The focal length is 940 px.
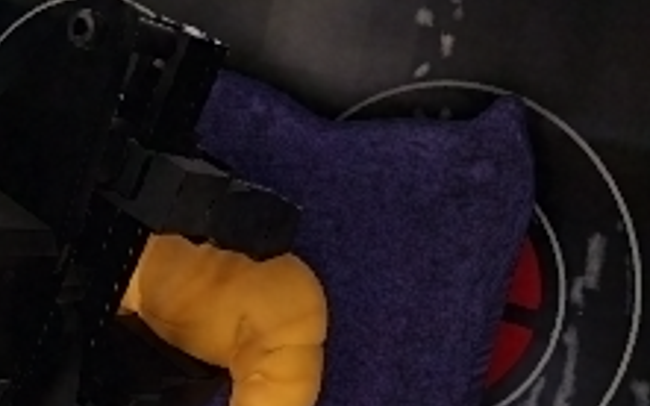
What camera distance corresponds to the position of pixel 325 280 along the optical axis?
20.8 cm

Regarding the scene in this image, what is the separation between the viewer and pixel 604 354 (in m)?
0.19

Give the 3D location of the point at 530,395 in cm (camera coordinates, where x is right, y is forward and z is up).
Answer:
(4.3, 19.8, -4.1)

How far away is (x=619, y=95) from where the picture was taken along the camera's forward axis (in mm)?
194

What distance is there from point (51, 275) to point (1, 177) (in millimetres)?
20

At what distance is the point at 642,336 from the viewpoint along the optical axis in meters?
0.19

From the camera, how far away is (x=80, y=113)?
0.468 feet

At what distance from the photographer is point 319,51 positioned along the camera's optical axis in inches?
8.95

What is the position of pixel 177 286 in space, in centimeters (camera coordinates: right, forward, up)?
(-3.0, 18.9, -1.7)

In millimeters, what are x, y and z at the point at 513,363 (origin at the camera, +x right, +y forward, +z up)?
(40, 200, -34)

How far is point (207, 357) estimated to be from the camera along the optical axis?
7.74 inches

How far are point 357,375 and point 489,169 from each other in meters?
0.05

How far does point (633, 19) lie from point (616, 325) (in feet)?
0.20

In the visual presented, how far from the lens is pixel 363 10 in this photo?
0.730ft

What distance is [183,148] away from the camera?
16.5cm
